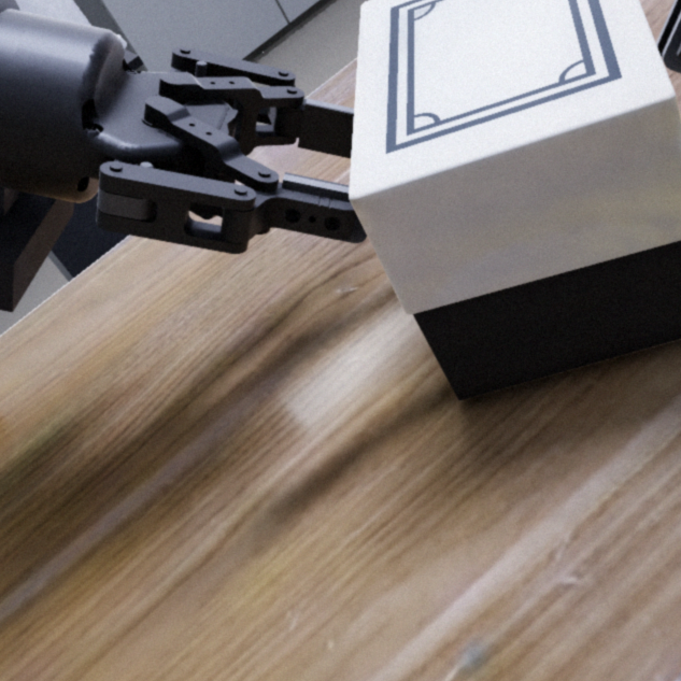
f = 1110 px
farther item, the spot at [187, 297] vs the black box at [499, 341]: the spot at [187, 297]
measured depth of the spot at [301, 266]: 59.5 centimetres
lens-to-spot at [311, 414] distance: 50.7 centimetres
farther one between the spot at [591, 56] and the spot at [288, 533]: the spot at [288, 533]
